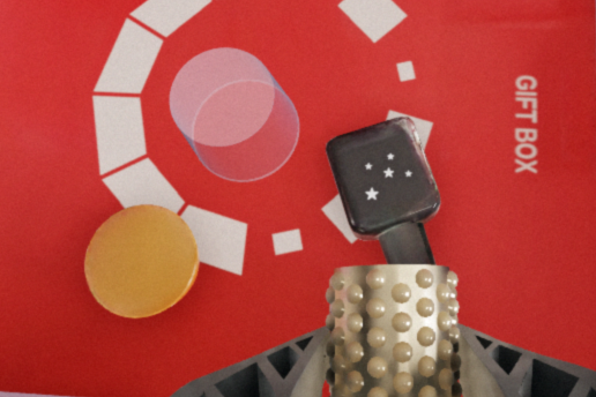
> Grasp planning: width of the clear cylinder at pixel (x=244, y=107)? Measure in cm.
around 3.7 cm
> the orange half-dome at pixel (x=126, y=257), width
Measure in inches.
around 1.6 in
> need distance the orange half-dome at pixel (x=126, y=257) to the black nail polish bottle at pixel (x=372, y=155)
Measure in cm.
around 9.4 cm
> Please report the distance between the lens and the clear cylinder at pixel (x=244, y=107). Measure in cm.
around 19.3 cm
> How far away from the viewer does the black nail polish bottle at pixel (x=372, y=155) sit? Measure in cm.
around 20.3 cm
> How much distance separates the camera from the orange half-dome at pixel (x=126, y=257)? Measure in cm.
around 20.0 cm
